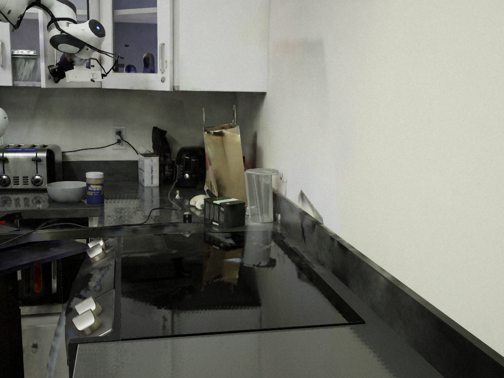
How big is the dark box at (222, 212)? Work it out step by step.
Physical span: about 15.3 cm
Opposite edges: (203, 212), (244, 212)
Apparent span = 244 - 203 = 41 px
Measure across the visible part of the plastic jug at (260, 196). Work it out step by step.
Physical span: about 9.4 cm
Opposite edges: (247, 197), (272, 196)
Apparent span = sqrt((272 - 247)^2 + (197 - 196)^2) = 25 px
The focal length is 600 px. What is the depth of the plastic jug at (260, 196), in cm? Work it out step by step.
Depth = focal length * physical span / apparent span = 600 * 9.4 / 25 = 225.6 cm
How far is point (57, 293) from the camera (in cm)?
250.8
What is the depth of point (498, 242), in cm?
92.5
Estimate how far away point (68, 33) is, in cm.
193.0
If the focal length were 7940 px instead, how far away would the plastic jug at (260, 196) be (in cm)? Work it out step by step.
Depth = focal length * physical span / apparent span = 7940 * 9.4 / 25 = 2985.4 cm
